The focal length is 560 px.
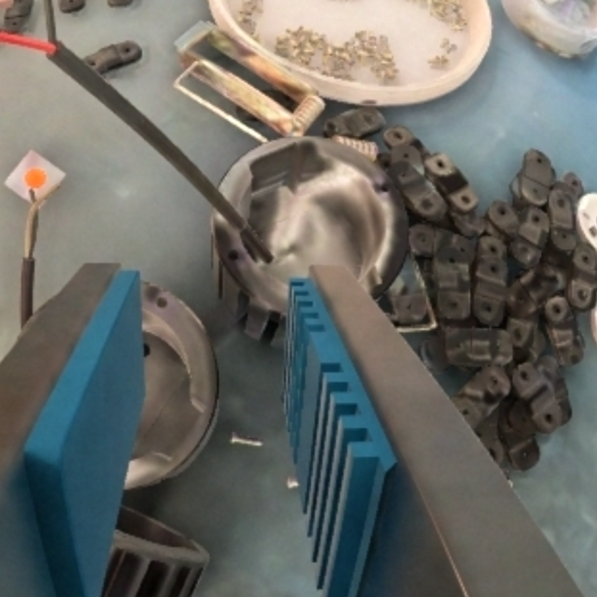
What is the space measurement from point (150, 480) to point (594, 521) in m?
0.15

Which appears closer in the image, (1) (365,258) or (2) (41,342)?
(2) (41,342)

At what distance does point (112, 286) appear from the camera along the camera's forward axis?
72mm

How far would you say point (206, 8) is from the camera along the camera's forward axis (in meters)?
0.20

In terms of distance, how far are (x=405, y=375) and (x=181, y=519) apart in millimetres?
119

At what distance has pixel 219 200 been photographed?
0.12 metres

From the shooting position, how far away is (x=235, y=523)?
15.0cm

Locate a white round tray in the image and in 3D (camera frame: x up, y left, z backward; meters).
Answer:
(371,10), at (0.119, -0.033, -0.212)

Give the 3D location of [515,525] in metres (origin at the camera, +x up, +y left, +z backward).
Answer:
(-0.014, -0.014, -0.032)

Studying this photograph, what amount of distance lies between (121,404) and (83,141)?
0.14m

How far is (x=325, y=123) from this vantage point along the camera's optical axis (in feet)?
0.62

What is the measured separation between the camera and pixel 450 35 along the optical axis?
21.4 cm

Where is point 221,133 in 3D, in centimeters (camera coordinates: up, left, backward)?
(5.7, 2.5, -18.6)

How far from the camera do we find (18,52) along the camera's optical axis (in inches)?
7.38

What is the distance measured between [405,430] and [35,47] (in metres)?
0.07

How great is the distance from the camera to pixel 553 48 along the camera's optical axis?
0.722ft
